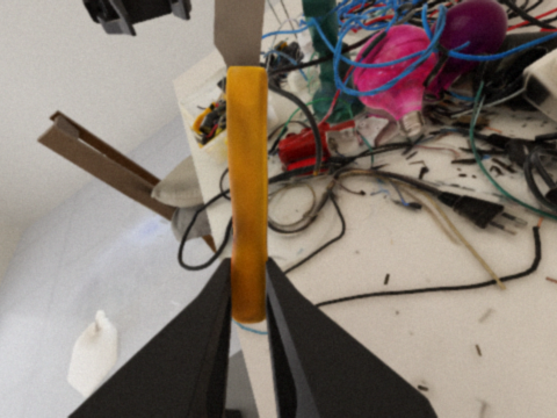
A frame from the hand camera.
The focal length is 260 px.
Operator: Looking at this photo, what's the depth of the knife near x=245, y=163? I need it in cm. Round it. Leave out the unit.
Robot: 9
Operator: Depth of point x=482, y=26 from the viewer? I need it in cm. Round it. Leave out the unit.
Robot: 29
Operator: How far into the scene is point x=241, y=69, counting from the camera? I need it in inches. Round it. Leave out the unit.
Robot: 3
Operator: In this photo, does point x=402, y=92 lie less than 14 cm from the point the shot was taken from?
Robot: no
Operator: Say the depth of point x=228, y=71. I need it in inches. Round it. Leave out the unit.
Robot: 3
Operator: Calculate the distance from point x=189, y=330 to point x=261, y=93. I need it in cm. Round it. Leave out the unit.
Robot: 7
